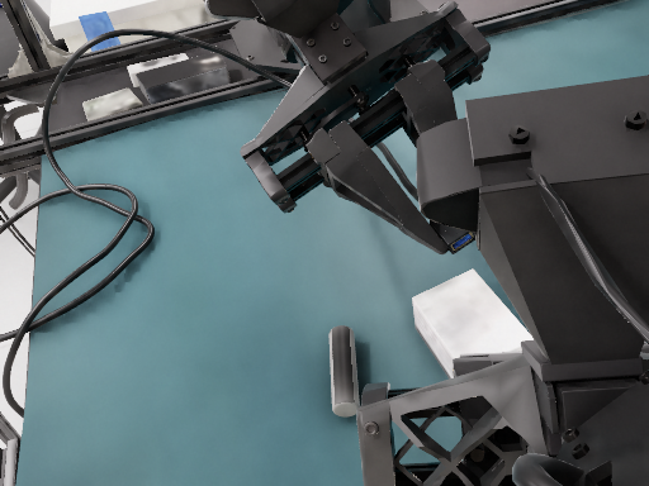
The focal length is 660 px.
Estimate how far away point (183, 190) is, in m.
0.58
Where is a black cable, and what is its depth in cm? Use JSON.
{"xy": [13, 404], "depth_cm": 49.4}
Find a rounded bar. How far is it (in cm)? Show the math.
Location: (345, 404)
Endpoints: (331, 372), (357, 370)
Span in the image = sqrt((357 - 331)^2 + (372 - 370)^2) = 26 px
Physical span: about 1.6 cm
Depth = focal length * physical span / span in the image = 660 * 1.6 / 26 = 40.6 cm
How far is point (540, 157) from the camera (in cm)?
17.4
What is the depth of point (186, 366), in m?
0.43
